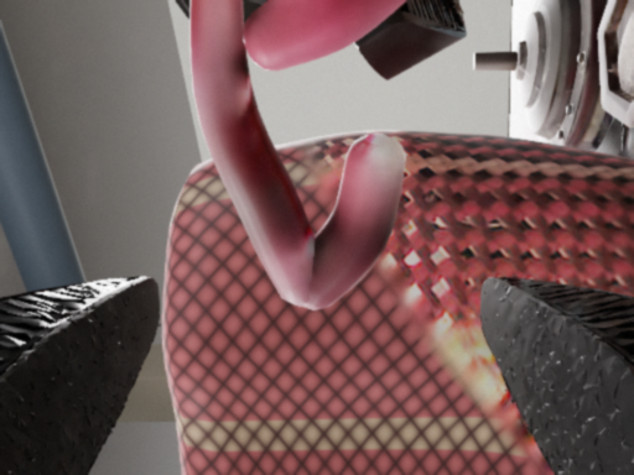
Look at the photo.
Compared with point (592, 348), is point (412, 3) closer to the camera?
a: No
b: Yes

a

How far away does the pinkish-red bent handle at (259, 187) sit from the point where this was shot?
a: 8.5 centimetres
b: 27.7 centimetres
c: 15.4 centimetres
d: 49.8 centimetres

c

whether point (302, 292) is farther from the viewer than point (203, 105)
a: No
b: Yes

b

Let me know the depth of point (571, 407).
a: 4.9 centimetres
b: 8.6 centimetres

b

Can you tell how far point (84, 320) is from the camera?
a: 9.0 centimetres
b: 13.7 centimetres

a

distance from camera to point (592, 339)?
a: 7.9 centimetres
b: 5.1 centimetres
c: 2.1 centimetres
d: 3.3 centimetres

a

